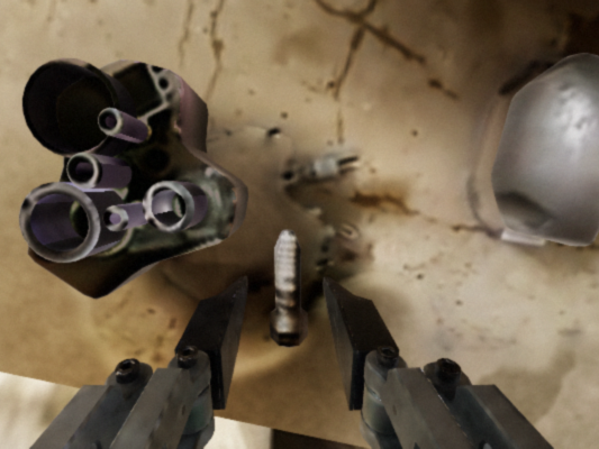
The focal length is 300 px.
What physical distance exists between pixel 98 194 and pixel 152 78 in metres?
0.049

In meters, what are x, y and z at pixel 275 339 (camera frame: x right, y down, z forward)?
(-0.011, 0.053, 0.136)

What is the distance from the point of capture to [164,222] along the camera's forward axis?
0.331 ft

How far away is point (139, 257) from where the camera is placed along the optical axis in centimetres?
11.9

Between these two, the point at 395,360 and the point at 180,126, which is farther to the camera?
the point at 180,126

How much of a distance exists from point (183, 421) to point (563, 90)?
17.0cm

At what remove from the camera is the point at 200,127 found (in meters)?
0.142

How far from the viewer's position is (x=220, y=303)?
0.100m

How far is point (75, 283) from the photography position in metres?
0.119

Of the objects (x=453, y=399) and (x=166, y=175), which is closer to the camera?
(x=453, y=399)

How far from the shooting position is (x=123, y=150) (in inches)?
4.46

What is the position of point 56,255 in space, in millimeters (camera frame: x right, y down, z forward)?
(-84, 11, 97)

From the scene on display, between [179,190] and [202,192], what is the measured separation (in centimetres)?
1.8

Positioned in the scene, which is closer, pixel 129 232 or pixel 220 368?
pixel 220 368

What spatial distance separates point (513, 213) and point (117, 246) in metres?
0.172

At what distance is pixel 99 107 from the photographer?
11.1 cm

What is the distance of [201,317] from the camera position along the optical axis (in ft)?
0.303
